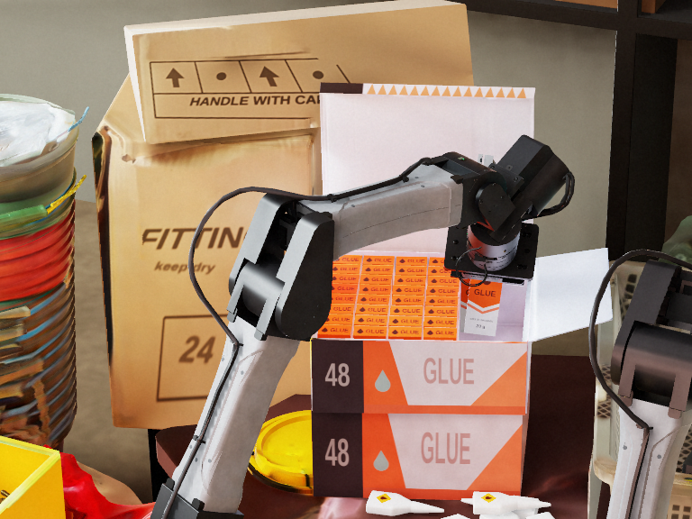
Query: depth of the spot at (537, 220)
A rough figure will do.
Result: 3.3 metres
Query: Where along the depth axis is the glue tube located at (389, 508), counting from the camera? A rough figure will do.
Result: 2.3 metres
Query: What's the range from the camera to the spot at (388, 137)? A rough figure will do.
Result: 2.4 metres
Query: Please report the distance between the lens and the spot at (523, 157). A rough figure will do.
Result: 2.2 metres
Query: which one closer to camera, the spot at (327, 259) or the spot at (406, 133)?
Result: the spot at (327, 259)
